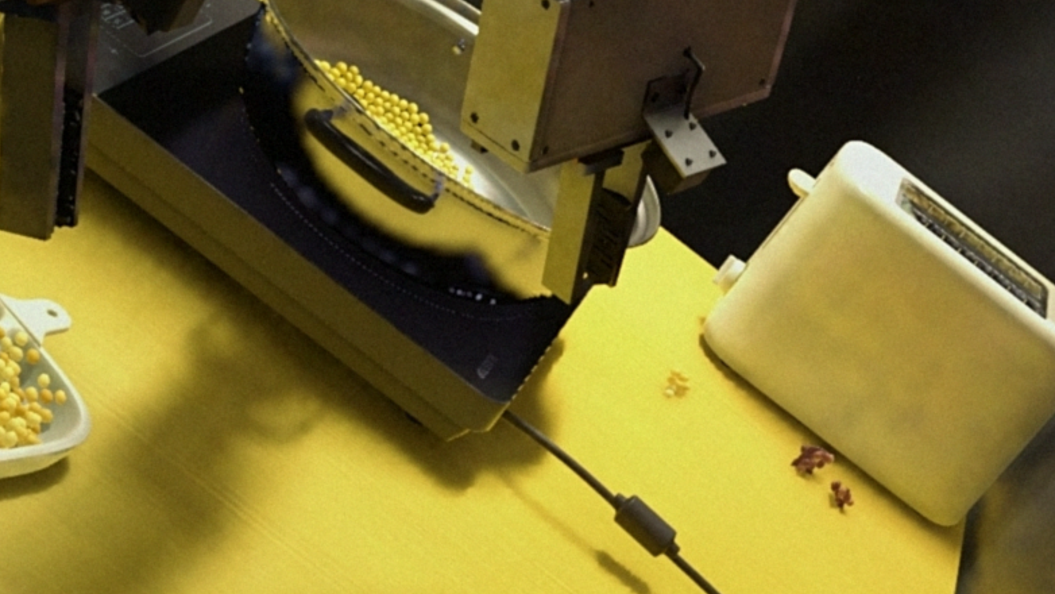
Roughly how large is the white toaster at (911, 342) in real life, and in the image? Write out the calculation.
Physical size: about 23.3 cm
Edges: (770, 233), (1033, 436)
Size in pixels = sqrt((1033 - 770)^2 + (436 - 233)^2) = 332 px
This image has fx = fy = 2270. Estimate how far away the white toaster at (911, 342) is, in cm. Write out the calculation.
Distance from the camera = focal length * physical size / size in pixels = 2270 * 23.3 / 332 = 159.3 cm
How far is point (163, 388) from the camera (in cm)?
116.0
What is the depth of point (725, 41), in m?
1.03
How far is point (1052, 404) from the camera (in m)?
1.59
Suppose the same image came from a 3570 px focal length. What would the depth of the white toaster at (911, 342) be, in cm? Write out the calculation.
Distance from the camera = focal length * physical size / size in pixels = 3570 * 23.3 / 332 = 250.5 cm
